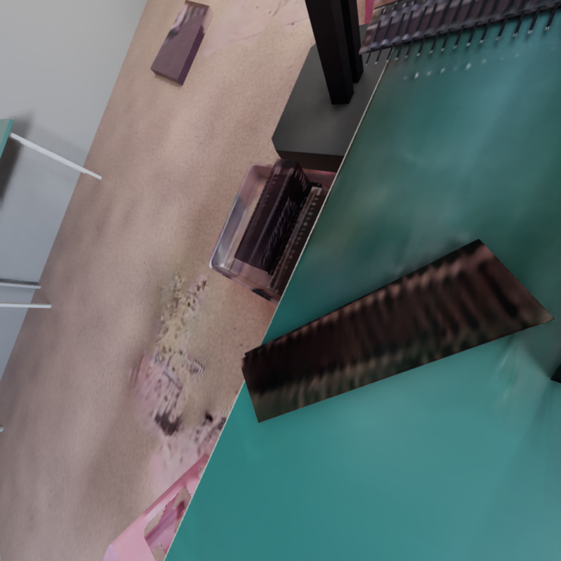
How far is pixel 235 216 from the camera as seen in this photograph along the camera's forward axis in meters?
0.714

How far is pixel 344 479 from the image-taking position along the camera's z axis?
214 mm

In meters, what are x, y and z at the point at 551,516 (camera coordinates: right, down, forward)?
(0.201, 0.175, 0.150)

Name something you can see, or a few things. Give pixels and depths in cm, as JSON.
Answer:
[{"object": "pink stool", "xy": [131, 539], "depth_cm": 80.0}]

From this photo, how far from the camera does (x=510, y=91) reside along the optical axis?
0.202m

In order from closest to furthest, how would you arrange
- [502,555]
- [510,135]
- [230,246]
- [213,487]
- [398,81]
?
[502,555] < [510,135] < [398,81] < [213,487] < [230,246]

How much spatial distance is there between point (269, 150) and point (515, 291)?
152.3 centimetres

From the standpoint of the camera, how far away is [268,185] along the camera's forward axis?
50.5cm

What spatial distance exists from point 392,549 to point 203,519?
0.813 ft

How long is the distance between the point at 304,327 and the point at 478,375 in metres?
0.159

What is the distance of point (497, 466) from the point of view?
0.546 ft

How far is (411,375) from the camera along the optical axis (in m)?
0.202

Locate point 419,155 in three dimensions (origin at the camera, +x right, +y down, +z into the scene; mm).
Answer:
(158, -142, 231)

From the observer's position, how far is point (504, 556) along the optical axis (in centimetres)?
15.7

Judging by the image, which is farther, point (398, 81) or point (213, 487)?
point (213, 487)

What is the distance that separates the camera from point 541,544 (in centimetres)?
15.0

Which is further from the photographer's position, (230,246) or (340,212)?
(230,246)

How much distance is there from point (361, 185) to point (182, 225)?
171.6 centimetres
